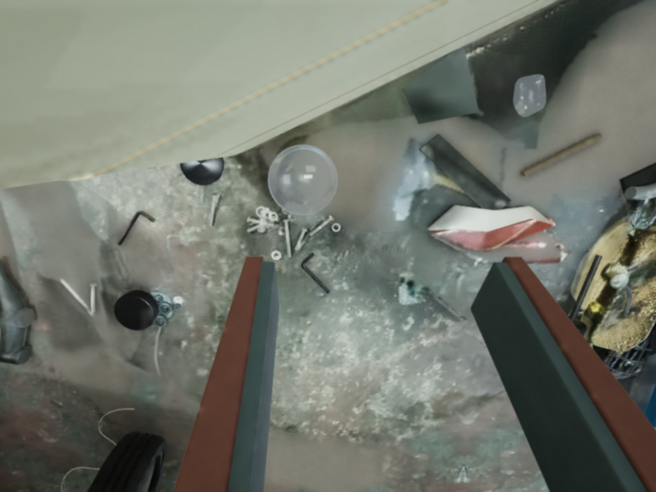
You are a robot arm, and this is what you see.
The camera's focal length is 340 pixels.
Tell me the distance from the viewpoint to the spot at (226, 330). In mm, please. I'd say 68 millimetres.
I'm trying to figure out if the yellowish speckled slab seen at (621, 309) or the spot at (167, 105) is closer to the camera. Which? The spot at (167, 105) is closer.
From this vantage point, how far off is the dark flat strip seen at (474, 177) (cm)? 37.3 centimetres or so.
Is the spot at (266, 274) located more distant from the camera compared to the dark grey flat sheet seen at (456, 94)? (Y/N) N
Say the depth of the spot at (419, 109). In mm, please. About 352 millimetres from the camera.
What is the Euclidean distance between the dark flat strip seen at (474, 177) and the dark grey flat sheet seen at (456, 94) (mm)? ~87 millimetres
